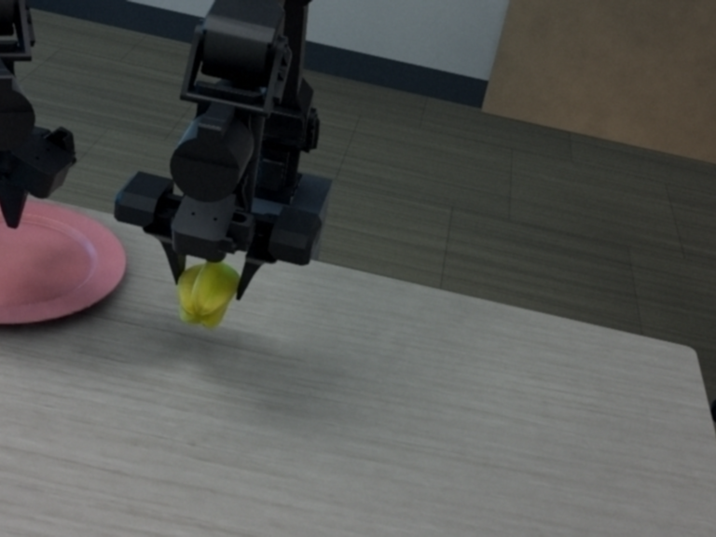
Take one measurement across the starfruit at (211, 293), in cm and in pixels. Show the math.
Physical size ~ 5.4 cm
Edges: (178, 285), (231, 299)
Size in pixels = sqrt((231 - 178)**2 + (299 - 285)**2) = 55 px
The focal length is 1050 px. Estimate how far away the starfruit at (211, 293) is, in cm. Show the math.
Distance = focal length * physical size / size in pixels = 1050 * 5.4 / 55 = 103.1 cm
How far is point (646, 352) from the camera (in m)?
1.215
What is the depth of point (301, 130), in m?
1.290
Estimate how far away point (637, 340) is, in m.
1.234
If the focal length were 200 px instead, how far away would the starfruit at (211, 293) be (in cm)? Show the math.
Distance = focal length * physical size / size in pixels = 200 * 5.4 / 55 = 19.6 cm
